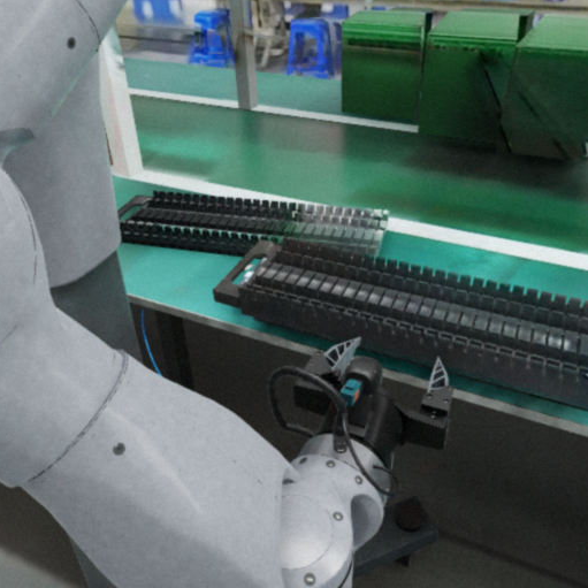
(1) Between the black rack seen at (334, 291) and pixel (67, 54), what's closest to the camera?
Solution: pixel (67, 54)
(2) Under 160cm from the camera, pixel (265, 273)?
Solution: Yes.
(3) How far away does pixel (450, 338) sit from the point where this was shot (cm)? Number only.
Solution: 59.7
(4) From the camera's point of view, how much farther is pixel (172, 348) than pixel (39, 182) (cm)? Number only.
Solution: 86.4
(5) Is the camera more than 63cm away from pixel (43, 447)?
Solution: No.
